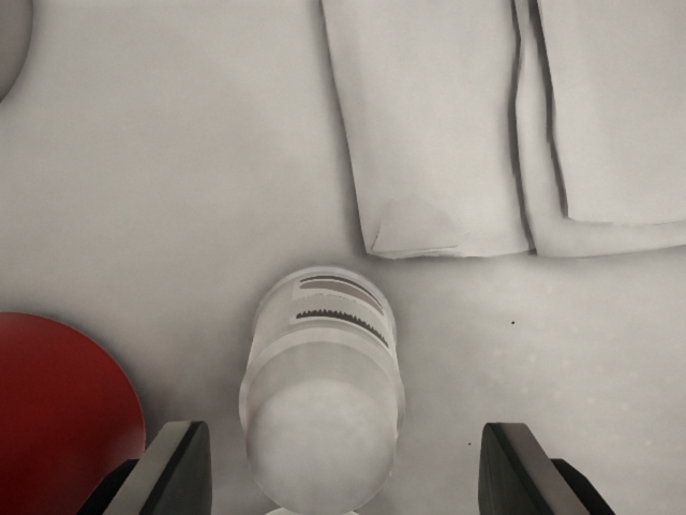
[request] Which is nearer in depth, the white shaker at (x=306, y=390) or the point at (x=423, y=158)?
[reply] the white shaker at (x=306, y=390)
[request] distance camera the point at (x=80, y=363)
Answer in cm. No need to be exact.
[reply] roughly 14 cm
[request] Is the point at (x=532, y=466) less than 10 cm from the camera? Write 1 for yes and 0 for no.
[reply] 1
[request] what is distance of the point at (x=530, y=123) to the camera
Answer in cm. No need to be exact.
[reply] roughly 13 cm
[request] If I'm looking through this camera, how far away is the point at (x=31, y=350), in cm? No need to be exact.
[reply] roughly 13 cm
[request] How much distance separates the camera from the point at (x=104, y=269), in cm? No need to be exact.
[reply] roughly 15 cm
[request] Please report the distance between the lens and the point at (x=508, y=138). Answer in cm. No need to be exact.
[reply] roughly 14 cm
